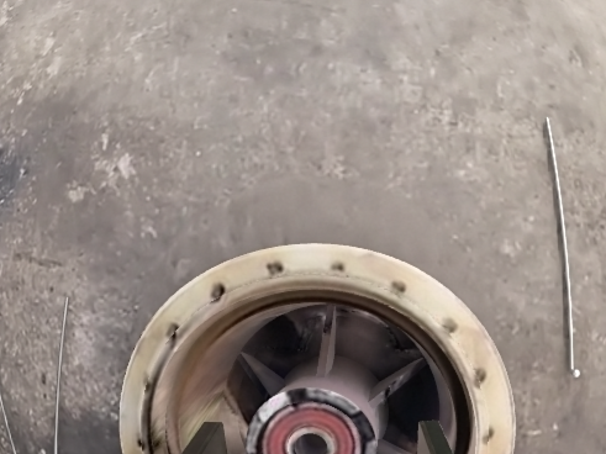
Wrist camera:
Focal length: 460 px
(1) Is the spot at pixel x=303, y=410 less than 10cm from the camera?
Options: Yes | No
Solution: No
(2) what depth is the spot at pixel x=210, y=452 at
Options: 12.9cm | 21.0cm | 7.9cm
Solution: 12.9cm
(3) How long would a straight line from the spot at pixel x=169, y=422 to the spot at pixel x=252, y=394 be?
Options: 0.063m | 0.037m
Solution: 0.063m
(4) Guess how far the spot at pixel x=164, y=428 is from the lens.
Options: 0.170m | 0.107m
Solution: 0.170m
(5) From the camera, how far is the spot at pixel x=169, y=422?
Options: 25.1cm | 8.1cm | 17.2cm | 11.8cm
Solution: 17.2cm
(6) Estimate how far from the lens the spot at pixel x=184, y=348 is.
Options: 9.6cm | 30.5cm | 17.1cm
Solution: 17.1cm
